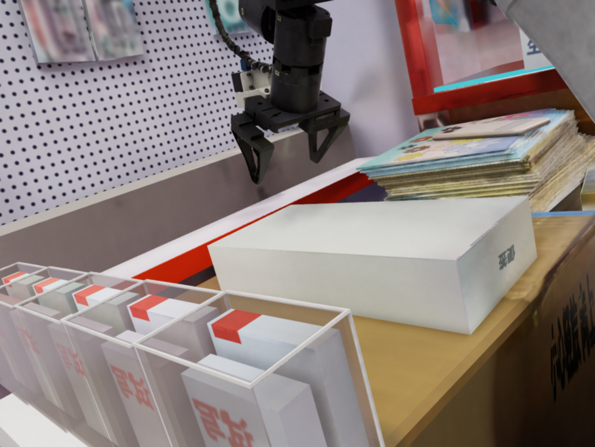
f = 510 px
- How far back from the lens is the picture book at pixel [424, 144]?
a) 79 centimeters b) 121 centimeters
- a) 79 centimeters
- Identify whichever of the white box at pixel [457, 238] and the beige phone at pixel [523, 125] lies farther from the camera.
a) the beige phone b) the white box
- a) the beige phone
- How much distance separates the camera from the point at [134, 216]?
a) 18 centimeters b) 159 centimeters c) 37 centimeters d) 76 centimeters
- d) 76 centimeters
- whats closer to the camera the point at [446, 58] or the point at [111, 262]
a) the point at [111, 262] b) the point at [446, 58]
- a) the point at [111, 262]
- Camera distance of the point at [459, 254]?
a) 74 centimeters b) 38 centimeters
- b) 38 centimeters
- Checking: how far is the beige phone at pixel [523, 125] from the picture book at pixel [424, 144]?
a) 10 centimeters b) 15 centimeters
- b) 15 centimeters
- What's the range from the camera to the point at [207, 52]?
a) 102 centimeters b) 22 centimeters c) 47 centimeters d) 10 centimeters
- a) 102 centimeters
